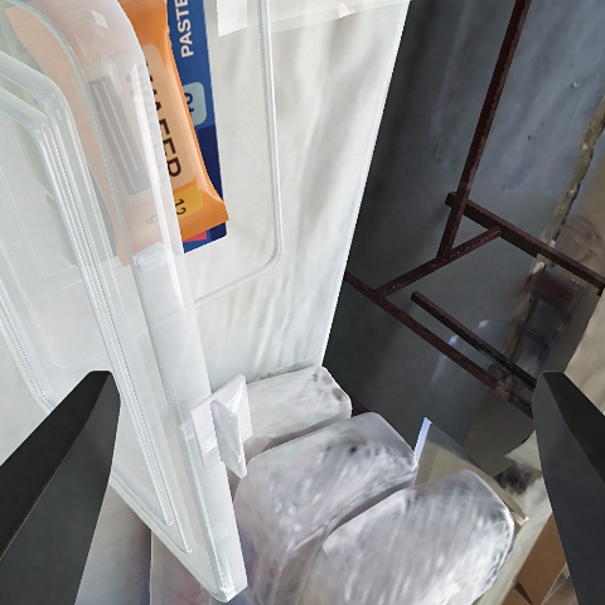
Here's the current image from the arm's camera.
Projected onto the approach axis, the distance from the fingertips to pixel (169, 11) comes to 123 mm.
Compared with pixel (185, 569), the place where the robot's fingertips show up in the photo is higher.
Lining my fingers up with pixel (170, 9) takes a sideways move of 48 mm left.
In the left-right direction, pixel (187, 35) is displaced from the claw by 45 mm left.
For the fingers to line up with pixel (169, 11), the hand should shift 49 mm left.
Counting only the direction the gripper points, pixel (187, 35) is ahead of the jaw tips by 126 mm.
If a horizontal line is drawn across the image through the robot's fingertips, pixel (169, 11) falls above it.
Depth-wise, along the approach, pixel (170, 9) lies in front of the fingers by 124 mm.
